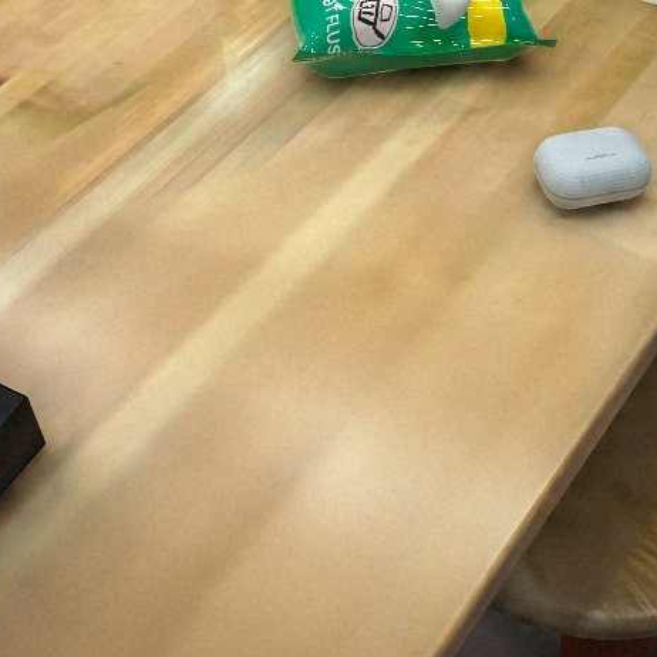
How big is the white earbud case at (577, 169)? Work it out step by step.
Actual size ≈ 6.2 cm
Opposite edges: (536, 177), (648, 156)
Size in the image = sqrt((648 - 536)^2 + (177 - 156)^2) = 114 px
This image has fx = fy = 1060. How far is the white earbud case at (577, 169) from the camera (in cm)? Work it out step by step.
Distance = focal length * actual size / size in the image = 1060 * 6.2 / 114 = 57.6 cm
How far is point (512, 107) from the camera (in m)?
0.69
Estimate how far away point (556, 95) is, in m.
0.69
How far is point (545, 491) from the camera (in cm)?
50.2
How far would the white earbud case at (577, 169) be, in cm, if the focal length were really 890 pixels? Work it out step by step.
Distance = focal length * actual size / size in the image = 890 * 6.2 / 114 = 48.4 cm
